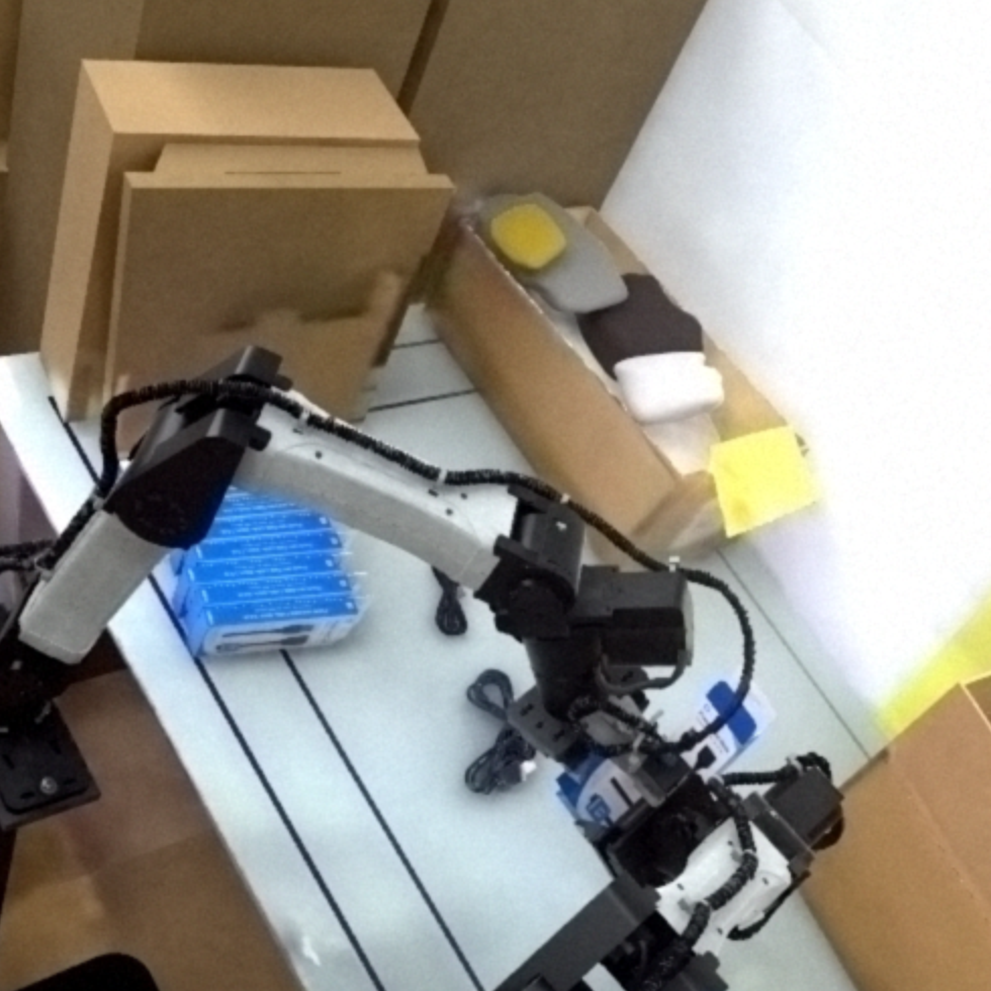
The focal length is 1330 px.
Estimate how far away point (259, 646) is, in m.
1.295
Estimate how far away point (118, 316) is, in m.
1.204
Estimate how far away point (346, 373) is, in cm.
143.3
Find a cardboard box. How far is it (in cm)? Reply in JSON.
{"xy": [174, 98], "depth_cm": 116.2}
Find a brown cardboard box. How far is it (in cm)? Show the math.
Position in the image: (589, 324)
Opposite edges: (525, 459), (691, 315)
Span in pixels = √((691 − 525)² + (459 − 315)²) = 220 px
Real span ≈ 26.3 cm
Distance from the camera = focal length × real span / span in pixels = 1330 × 26.3 / 220 = 159.0 cm
